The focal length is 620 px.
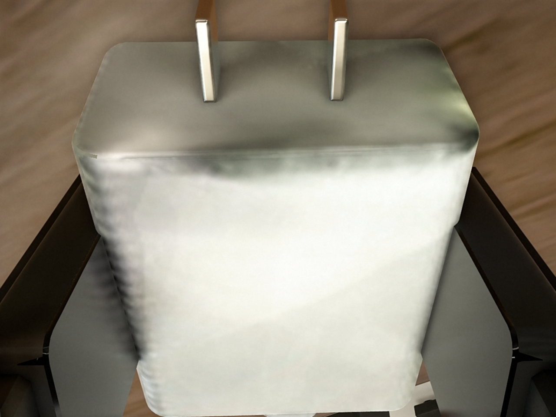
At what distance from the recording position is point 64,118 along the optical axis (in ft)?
0.346

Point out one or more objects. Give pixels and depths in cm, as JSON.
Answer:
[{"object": "white charger", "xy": [273, 290], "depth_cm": 7.0}]

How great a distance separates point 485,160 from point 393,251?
0.169 ft

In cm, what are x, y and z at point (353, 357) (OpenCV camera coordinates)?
(1.0, 1.9, 8.0)

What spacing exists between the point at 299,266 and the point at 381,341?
0.018 metres

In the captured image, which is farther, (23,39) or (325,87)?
(23,39)

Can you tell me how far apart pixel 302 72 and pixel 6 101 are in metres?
0.060

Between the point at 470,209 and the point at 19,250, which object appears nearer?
the point at 470,209

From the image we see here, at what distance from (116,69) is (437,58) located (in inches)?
1.38

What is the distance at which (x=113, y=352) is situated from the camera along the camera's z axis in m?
0.068

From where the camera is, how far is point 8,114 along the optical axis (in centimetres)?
10.5

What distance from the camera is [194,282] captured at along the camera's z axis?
0.225 feet

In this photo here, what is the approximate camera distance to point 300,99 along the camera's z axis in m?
0.063

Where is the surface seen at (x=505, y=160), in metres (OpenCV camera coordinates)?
(0.040, -0.008, 0.110)

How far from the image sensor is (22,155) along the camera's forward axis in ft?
0.363

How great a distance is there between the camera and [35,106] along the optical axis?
0.104 metres

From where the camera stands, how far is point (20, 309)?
5.4 cm

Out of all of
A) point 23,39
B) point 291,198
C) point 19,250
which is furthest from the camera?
point 19,250
